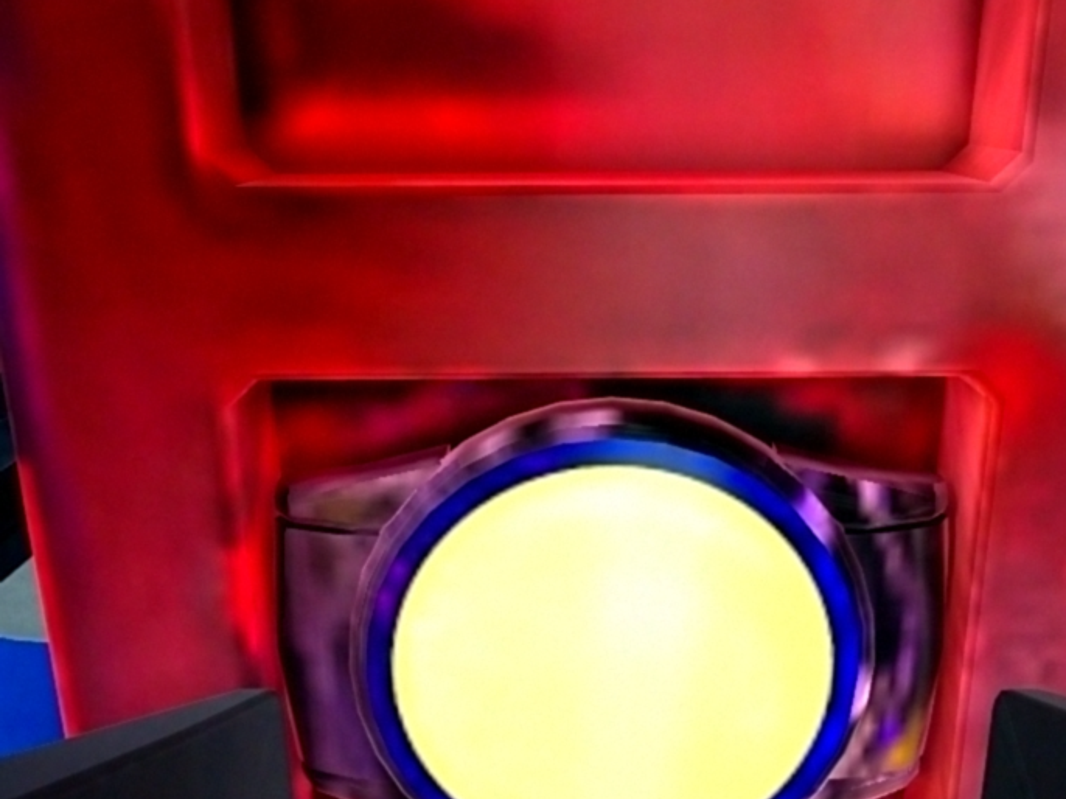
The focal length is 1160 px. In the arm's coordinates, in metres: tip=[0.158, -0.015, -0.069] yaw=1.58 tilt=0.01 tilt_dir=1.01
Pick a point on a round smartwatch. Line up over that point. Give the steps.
Round smartwatch: pixel (605, 614)
Spot straight below the gripper: (630, 671)
Gap right in the picture ~ -0.002 m
Gap up in the picture ~ 0.005 m
Picture right, in the arm's axes = (cos(yaw), sin(yaw)) = (cos(1.58), sin(1.58)) = (-0.009, 1.000)
Picture up, in the arm's axes = (-sin(yaw), cos(yaw)) = (-1.000, -0.009)
Move = gap right * picture right + gap up * picture up = -0.002 * (-0.009, 1.000) + 0.005 * (-1.000, -0.009) = (-0.005, -0.002) m
Target = tip + move = (0.158, -0.015) + (-0.005, -0.002) = (0.153, -0.017) m
Length of the move = sqrt((-0.005)**2 + (-0.002)**2) = 0.005 m
Lined up before the move (within 0.02 m)? 0.005 < 0.02, so yes
